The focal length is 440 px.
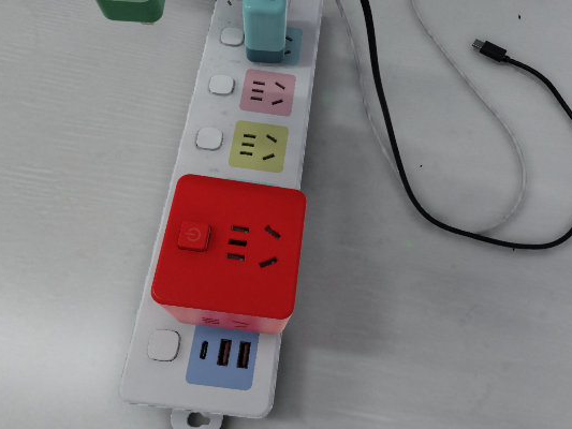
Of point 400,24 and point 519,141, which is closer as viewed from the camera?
point 519,141

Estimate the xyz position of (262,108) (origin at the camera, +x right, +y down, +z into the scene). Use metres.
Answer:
(-0.015, -0.069, 0.287)

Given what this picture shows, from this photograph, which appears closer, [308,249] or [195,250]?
[195,250]

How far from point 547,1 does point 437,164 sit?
0.677 ft

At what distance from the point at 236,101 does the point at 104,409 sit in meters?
0.198

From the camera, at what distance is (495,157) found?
31.5cm

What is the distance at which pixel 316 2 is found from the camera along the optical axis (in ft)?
1.063

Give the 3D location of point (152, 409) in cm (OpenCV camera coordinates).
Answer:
(-7.3, 10.8, 24.4)

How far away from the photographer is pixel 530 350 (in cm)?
26.5

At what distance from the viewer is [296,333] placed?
10.34 inches

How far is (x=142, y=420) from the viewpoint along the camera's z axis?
0.242 m

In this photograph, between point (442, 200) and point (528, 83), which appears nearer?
point (442, 200)

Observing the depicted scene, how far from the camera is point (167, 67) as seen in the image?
0.331m

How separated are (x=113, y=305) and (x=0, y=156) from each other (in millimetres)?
131

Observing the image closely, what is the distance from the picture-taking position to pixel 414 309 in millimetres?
271

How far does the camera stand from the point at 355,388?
25.2 cm

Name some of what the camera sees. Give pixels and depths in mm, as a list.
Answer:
- white charging cable (485, 228): 290 mm
- blue plug (260, 47): 285 mm
- red cube plug adapter (229, 253): 189 mm
- black usb cable (492, 49): 343 mm

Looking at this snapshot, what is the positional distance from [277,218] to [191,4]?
0.244 metres
